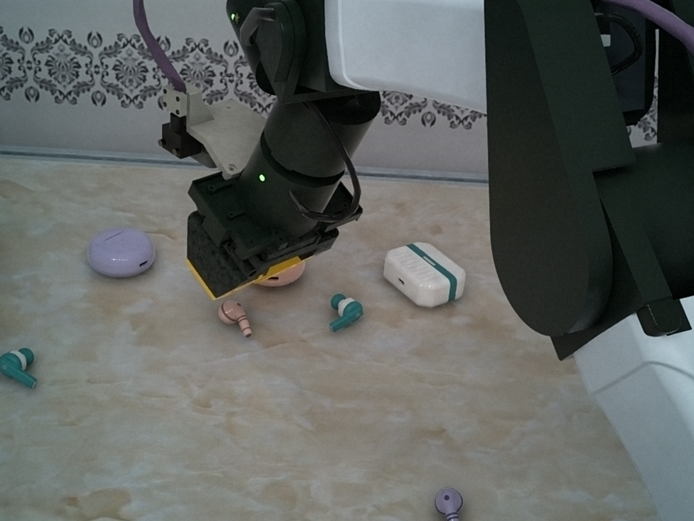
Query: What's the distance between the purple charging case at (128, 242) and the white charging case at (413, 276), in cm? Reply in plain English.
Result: The segment joining the purple charging case at (128, 242) and the white charging case at (413, 276) has a length of 21.9 centimeters.
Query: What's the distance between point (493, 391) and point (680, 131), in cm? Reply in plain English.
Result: The segment joining point (493, 391) and point (680, 131) has a length of 36.5 centimeters.
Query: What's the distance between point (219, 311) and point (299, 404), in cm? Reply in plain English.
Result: The segment joining point (219, 311) and point (299, 404) has a length of 10.6 centimeters.
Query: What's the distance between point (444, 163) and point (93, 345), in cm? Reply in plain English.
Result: The segment joining point (444, 163) and point (93, 345) has a length of 40.9 centimeters.
